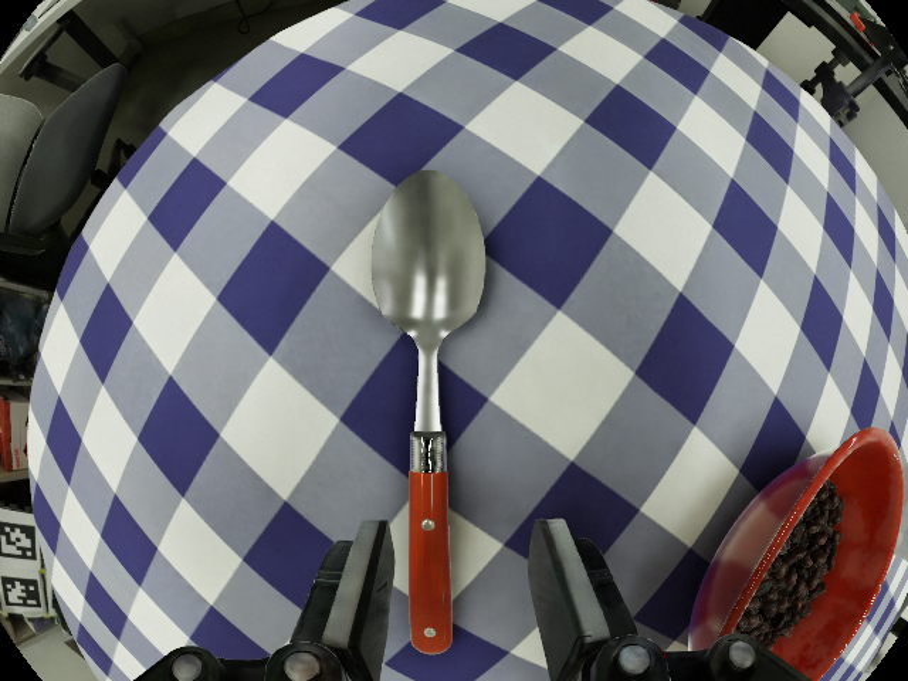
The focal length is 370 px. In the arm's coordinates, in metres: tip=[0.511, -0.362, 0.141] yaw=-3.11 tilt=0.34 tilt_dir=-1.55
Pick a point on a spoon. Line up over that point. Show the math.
Spoon: pixel (407, 243)
Where the gripper would land: (459, 489)
Gap right in the picture ~ -0.018 m
Gap up in the picture ~ 0.093 m
Picture right, in the arm's axes = (cos(yaw), sin(yaw)) = (cos(-3.11), sin(-3.11)) = (-1.000, -0.032)
Picture up, in the arm's axes = (-sin(yaw), cos(yaw)) = (0.032, -1.000)
Move = gap right * picture right + gap up * picture up = -0.018 * (-1.000, -0.032) + 0.093 * (0.032, -1.000) = (0.021, -0.092) m
New position = tip + move = (0.511, -0.362) + (0.021, -0.092) = (0.532, -0.454) m
Length of the move = sqrt(0.021**2 + (-0.092)**2) = 0.094 m
Lined up before the move (within 0.02 m)? 0.094 >= 0.02, so no
